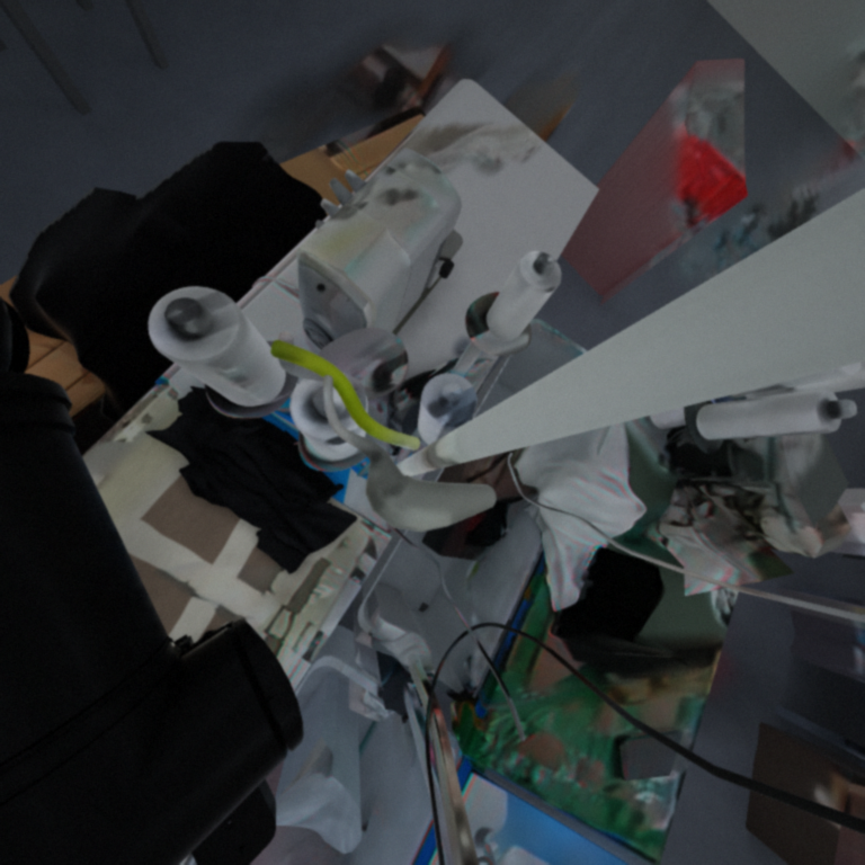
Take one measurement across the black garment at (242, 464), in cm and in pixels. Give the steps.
Actual size ≈ 35.5 cm
Endpoints: (178, 409), (332, 541)
Size in the image = √((332 - 178)² + (541 - 409)²) = 203 px
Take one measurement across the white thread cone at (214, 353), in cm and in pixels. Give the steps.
Actual size ≈ 8.4 cm
Endpoints: (197, 378), (242, 312)
Size in the image = √((242 - 197)² + (378 - 312)²) = 80 px
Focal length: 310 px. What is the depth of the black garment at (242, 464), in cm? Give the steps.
Distance from the camera = focal length × actual size / size in the image = 310 × 35.5 / 203 = 54.2 cm
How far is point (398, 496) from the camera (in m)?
0.164
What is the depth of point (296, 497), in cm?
56.5
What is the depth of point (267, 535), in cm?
55.0
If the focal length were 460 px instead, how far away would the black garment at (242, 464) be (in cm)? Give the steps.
Distance from the camera = focal length × actual size / size in the image = 460 × 35.5 / 203 = 80.4 cm
